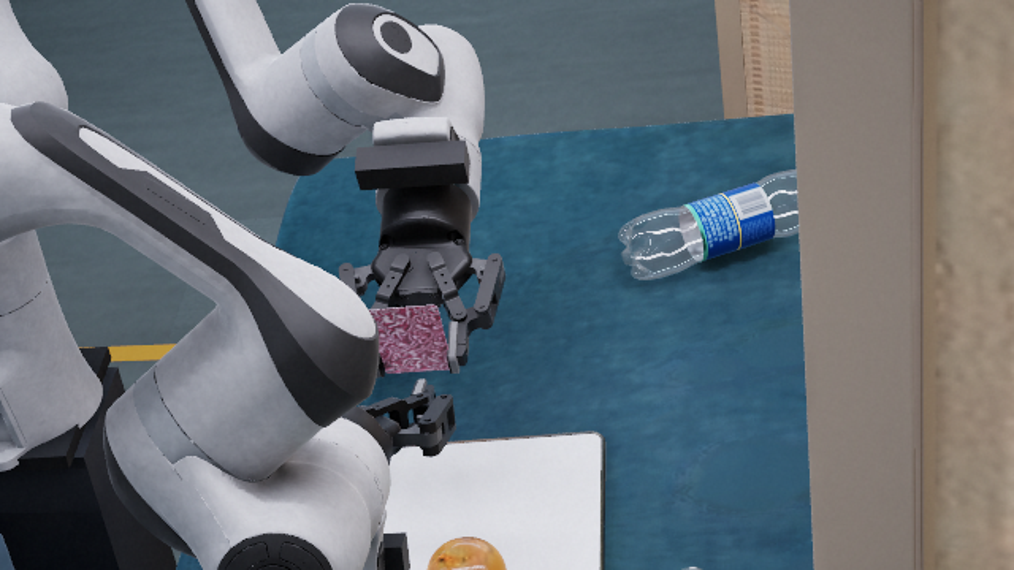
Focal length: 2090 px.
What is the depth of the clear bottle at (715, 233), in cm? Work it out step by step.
Real span ≈ 5.8 cm
Opposite edges: (703, 197), (722, 254)
Apparent span = √((722 − 703)² + (254 − 197)²) = 60 px
Depth = focal length × real span ÷ apparent span = 2090 × 5.8 ÷ 60 = 202.0 cm
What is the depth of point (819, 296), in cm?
64.1
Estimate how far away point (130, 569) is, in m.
2.044
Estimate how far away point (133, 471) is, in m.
1.222
